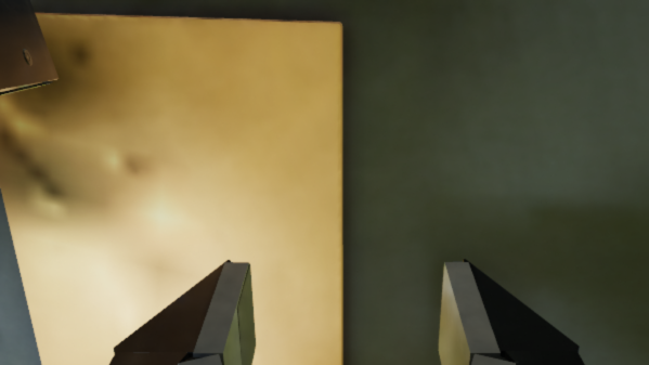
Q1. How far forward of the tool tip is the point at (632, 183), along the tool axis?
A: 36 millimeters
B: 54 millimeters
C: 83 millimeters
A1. A

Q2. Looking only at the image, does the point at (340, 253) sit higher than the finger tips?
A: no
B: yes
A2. B

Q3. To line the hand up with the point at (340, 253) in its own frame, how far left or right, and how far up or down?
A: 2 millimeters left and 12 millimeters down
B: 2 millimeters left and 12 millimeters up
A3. A

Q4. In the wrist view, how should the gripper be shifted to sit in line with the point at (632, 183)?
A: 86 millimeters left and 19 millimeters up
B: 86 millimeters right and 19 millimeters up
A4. B

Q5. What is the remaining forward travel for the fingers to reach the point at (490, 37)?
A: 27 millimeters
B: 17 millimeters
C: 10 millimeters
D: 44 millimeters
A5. D

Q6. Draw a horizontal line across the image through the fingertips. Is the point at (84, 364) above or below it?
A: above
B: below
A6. B

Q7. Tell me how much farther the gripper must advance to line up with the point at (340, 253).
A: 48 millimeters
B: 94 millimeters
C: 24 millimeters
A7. A

